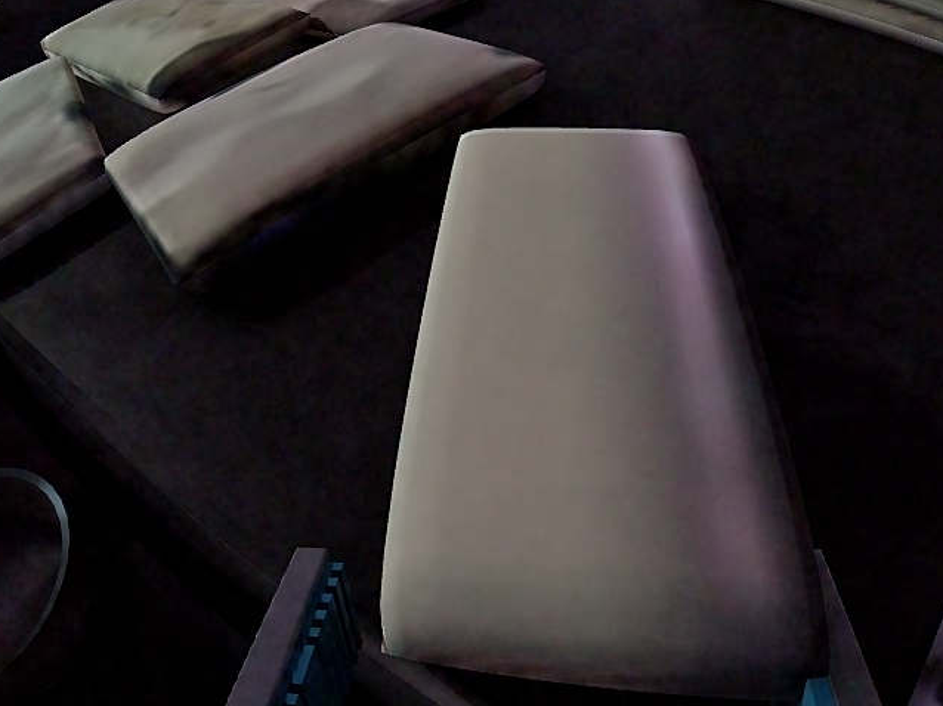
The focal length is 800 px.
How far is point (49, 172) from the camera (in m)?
0.236
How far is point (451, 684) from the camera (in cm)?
14.6
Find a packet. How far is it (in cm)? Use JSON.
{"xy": [577, 266], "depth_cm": 17.1}
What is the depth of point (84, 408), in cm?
20.7
